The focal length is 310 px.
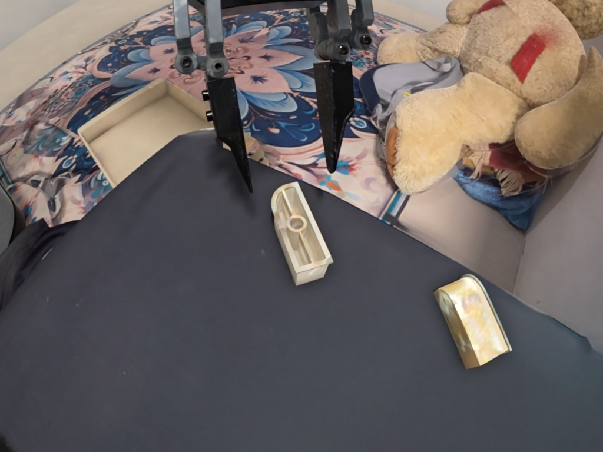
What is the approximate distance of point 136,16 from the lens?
4.299 ft

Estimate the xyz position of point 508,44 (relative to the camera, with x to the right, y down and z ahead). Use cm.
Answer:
(52.7, -46.2, 56.9)

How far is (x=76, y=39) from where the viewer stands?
1205mm

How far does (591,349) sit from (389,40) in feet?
3.721

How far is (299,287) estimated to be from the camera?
17.7cm

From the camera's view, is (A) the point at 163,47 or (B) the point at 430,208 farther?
(A) the point at 163,47

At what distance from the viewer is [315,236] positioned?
170mm

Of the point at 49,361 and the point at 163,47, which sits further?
the point at 163,47

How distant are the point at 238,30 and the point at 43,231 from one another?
3.771 feet

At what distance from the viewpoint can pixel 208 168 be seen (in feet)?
0.726

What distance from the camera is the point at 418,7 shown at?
1477mm

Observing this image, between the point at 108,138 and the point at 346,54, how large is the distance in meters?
0.732

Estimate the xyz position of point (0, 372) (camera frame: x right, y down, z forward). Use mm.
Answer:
(-206, 100, 123)

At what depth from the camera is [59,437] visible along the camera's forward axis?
0.112 meters

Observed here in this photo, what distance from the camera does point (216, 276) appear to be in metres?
0.177

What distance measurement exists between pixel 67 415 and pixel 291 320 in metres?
0.151

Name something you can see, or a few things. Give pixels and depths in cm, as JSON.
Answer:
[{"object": "cream block", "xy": [296, 223], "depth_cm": 17.9}]

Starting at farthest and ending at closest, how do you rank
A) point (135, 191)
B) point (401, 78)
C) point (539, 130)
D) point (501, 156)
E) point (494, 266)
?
point (401, 78), point (501, 156), point (494, 266), point (539, 130), point (135, 191)
